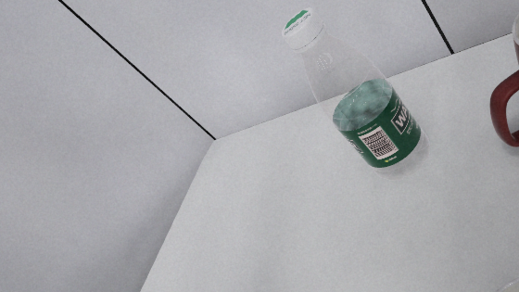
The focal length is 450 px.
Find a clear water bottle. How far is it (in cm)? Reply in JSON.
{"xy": [339, 82], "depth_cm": 35.3}
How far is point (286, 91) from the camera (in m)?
0.61
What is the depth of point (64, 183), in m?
0.59
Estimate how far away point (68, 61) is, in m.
0.60
